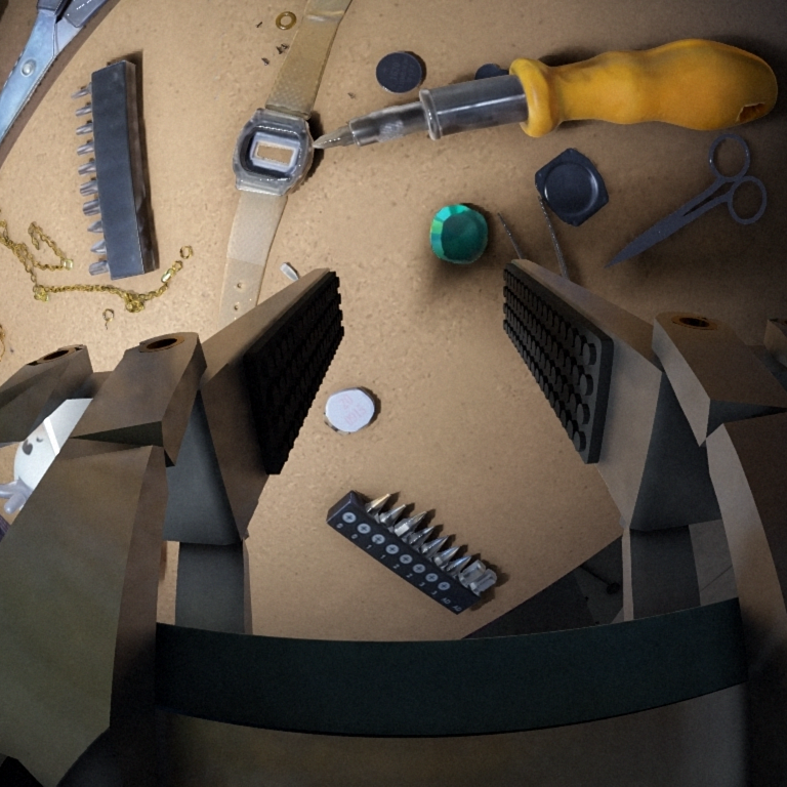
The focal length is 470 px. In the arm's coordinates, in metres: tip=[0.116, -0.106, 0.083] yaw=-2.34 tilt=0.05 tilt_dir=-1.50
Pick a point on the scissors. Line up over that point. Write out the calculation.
Scissors: at (17, 82)
Spot straight below the gripper: (417, 280)
Offset right in the image ~ -0.175 m
Offset up in the image ~ 0.117 m
Image right, in the arm's axes = (cos(yaw), sin(yaw)) = (cos(-2.34), sin(-2.34)) = (-0.696, -0.718)
Image up, in the arm's axes = (-sin(yaw), cos(yaw)) = (0.718, -0.696)
Move = offset right * image right + offset up * image up = -0.175 * (-0.696, -0.718) + 0.117 * (0.718, -0.696) = (0.206, 0.044) m
Goal = tip + move = (0.116, -0.106) + (0.206, 0.044) = (0.322, -0.062) m
Distance to move = sqrt(0.206**2 + 0.044**2) = 0.211 m
Lined up before moving (within 0.02 m)? 0.211 >= 0.02, so no
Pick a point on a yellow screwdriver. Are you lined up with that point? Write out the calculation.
Yellow screwdriver: at (694, 78)
Spot straight below the gripper: (417, 280)
Offset right in the image ~ 0.096 m
Offset up in the image ~ 0.075 m
Image right, in the arm's axes = (cos(yaw), sin(yaw)) = (cos(-2.34), sin(-2.34)) = (-0.696, -0.718)
Image up, in the arm's axes = (-sin(yaw), cos(yaw)) = (0.718, -0.696)
Move = offset right * image right + offset up * image up = 0.096 * (-0.696, -0.718) + 0.075 * (0.718, -0.696) = (-0.013, -0.121) m
Goal = tip + move = (0.116, -0.106) + (-0.013, -0.121) = (0.103, -0.227) m
Distance to move = sqrt((-0.013)**2 + (-0.121)**2) = 0.122 m
Lined up (within 0.02 m)? 0.122 >= 0.02, so no
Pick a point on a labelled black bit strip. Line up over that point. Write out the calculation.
Labelled black bit strip: at (463, 586)
Spot straight below the gripper: (417, 280)
Offset right in the image ~ 0.017 m
Offset up in the image ~ -0.141 m
Image right, in the arm's axes = (cos(yaw), sin(yaw)) = (cos(-2.34), sin(-2.34)) = (-0.696, -0.718)
Image up, in the arm's axes = (-sin(yaw), cos(yaw)) = (0.718, -0.696)
Move = offset right * image right + offset up * image up = 0.017 * (-0.696, -0.718) + (-0.141) * (0.718, -0.696) = (-0.113, 0.086) m
Goal = tip + move = (0.116, -0.106) + (-0.113, 0.086) = (0.003, -0.020) m
Distance to move = sqrt((-0.113)**2 + 0.086**2) = 0.142 m
Lined up before moving (within 0.02 m)? 0.142 >= 0.02, so no
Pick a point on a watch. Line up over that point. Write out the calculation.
Watch: at (299, 94)
Spot straight below the gripper: (417, 280)
Offset right in the image ~ -0.038 m
Offset up in the image ~ 0.072 m
Image right, in the arm's axes = (cos(yaw), sin(yaw)) = (cos(-2.34), sin(-2.34)) = (-0.696, -0.718)
Image up, in the arm's axes = (-sin(yaw), cos(yaw)) = (0.718, -0.696)
Move = offset right * image right + offset up * image up = -0.038 * (-0.696, -0.718) + 0.072 * (0.718, -0.696) = (0.078, -0.023) m
Goal = tip + move = (0.116, -0.106) + (0.078, -0.023) = (0.194, -0.129) m
Distance to move = sqrt(0.078**2 + (-0.023)**2) = 0.081 m
Lined up before moving (within 0.02 m)? 0.081 >= 0.02, so no
